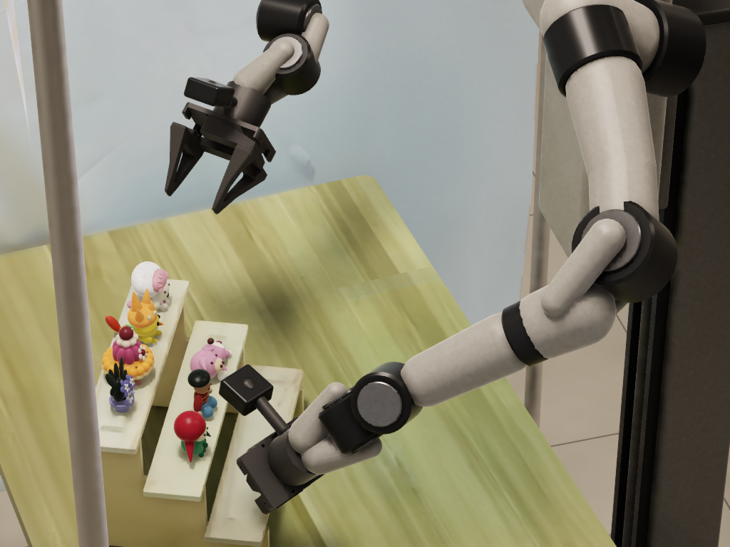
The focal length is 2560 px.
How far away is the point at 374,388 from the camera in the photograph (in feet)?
8.351

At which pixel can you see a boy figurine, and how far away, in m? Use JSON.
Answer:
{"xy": [202, 377], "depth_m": 2.790}

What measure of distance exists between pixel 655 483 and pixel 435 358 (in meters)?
0.759

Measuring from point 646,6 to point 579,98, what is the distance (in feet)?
0.534

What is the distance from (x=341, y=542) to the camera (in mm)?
2816

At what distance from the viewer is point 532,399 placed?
3767 millimetres

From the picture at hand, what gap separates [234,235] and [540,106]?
482mm

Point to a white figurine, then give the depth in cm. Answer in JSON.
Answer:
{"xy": [140, 276], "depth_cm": 285.1}

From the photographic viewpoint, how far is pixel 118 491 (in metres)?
2.761

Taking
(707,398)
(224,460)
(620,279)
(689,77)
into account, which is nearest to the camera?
(620,279)

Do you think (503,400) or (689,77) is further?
(503,400)

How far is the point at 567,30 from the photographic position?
8.394 feet

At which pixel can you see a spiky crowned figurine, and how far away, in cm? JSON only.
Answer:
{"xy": [145, 324], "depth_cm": 280.6}

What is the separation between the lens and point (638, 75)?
2.545m

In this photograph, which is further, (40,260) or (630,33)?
(40,260)

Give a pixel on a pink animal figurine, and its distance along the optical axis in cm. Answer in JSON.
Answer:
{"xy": [216, 350], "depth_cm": 287.4}

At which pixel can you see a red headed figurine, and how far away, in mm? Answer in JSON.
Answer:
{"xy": [192, 430], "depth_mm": 2735}

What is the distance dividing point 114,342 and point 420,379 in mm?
398

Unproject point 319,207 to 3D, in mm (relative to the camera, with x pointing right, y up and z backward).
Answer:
(-60, 85, -3315)

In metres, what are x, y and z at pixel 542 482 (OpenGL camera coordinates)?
(0.201, -0.237, -2.893)

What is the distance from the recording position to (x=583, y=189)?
9.394 ft

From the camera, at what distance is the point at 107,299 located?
3.162 metres
